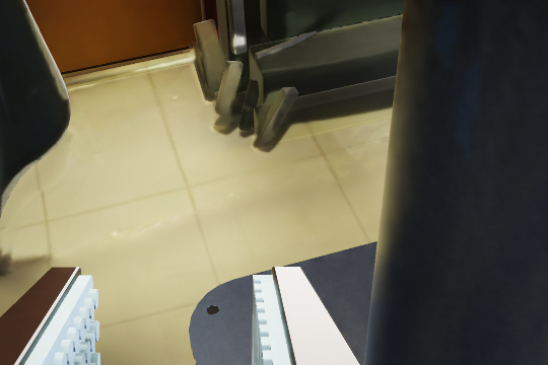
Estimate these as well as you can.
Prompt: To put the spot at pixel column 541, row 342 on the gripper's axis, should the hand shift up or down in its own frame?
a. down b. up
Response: a

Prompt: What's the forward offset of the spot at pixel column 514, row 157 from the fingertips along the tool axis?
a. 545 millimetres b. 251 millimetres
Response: b

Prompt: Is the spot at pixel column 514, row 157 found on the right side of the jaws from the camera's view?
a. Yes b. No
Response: a

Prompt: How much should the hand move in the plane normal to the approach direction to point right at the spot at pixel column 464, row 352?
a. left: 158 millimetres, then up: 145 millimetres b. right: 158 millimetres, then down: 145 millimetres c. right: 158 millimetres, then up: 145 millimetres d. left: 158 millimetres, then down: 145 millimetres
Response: b

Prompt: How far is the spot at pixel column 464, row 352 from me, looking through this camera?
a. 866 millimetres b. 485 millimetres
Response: b

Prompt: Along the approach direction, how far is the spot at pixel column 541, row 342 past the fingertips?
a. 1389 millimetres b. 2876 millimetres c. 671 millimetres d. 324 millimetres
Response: d

